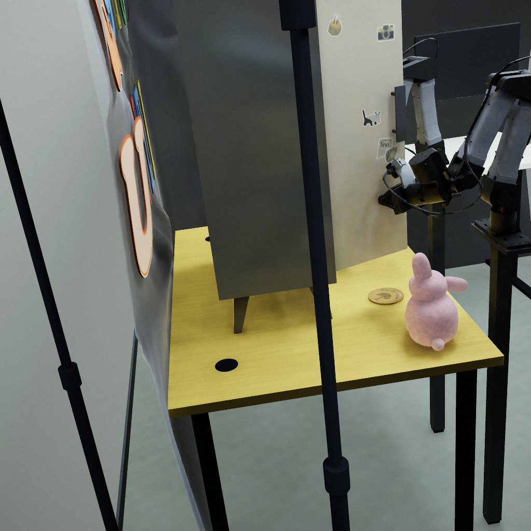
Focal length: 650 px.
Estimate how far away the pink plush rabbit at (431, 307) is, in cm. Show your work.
True size ≈ 18.0 cm
Opposite edges: (422, 344), (440, 273)
Size in the image = √((440 - 422)² + (344 - 273)²) = 73 px
Distance from the camera = focal length · true size / size in the image = 650 · 18.0 / 73 = 160.3 cm
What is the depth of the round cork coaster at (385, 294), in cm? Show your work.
True size ≈ 10.2 cm
Opposite edges: (368, 296), (403, 296)
Size in the image = 403 - 368 = 35 px
Distance from the camera = focal length · true size / size in the image = 650 · 10.2 / 35 = 189.4 cm
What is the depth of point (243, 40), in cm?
145.8
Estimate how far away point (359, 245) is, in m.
1.75
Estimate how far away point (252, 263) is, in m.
1.67
